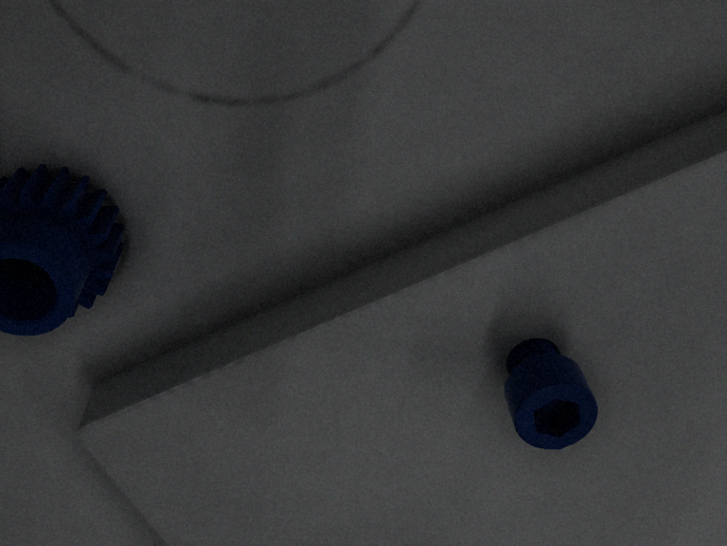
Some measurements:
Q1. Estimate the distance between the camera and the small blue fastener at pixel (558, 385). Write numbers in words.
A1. twelve centimetres

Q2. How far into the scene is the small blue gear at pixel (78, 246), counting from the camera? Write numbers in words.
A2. thirteen centimetres

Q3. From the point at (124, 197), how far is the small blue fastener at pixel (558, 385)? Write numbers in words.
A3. seven centimetres

